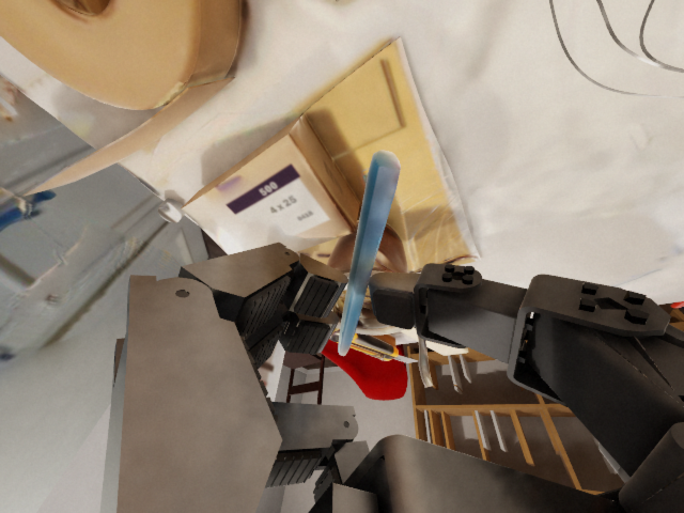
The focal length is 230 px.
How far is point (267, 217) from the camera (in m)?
0.203
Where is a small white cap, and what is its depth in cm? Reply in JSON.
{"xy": [168, 205], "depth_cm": 25.2}
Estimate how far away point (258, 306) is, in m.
0.073
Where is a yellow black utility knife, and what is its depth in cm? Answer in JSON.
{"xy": [372, 342], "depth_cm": 38.7}
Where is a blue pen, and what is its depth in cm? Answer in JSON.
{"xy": [373, 195], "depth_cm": 7.3}
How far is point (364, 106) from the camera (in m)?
0.171
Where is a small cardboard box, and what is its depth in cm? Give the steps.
Pixel: (315, 211)
Endpoints: (241, 160), (306, 247)
Size in the image = sqrt((306 - 241)^2 + (247 - 160)^2) = 109 px
Real size: about 9.3 cm
Distance from the camera = focal length * real size / size in the image = 230 * 9.3 / 109 = 19.6 cm
